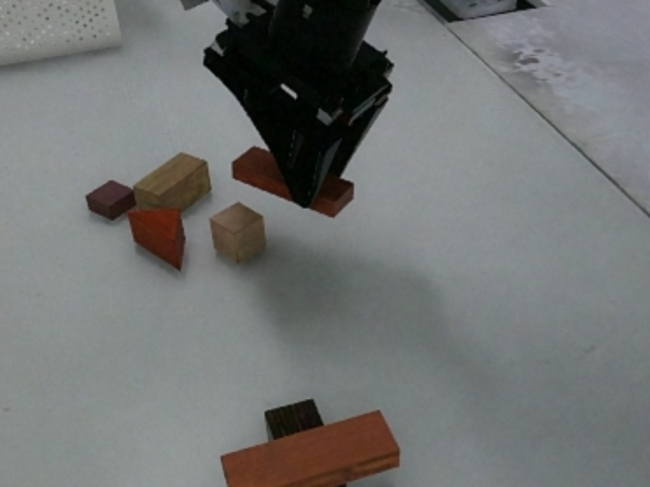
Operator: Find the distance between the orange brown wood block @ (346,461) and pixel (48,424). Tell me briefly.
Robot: Straight line: 19.9 cm.
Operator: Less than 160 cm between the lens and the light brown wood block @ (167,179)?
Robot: Yes.
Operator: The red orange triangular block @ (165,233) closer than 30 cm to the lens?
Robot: No.
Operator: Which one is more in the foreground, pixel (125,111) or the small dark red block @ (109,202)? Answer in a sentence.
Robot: The closer one is the small dark red block @ (109,202).
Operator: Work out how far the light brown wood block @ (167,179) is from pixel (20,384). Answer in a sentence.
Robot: The distance is about 20.6 cm.
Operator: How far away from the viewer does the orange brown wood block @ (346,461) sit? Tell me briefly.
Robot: 40.6 cm from the camera.
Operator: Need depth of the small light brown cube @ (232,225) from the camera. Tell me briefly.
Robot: About 59.7 cm from the camera.
